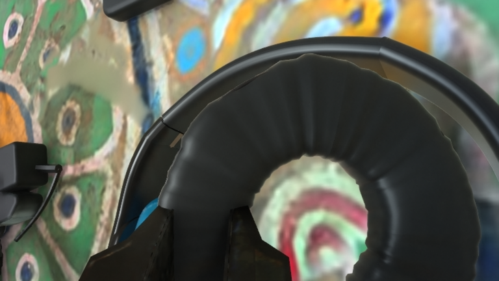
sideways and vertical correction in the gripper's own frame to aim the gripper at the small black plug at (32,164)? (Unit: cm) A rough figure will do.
Left by 15 centimeters / down by 8 centimeters
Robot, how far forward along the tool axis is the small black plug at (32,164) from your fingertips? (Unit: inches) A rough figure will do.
5 inches
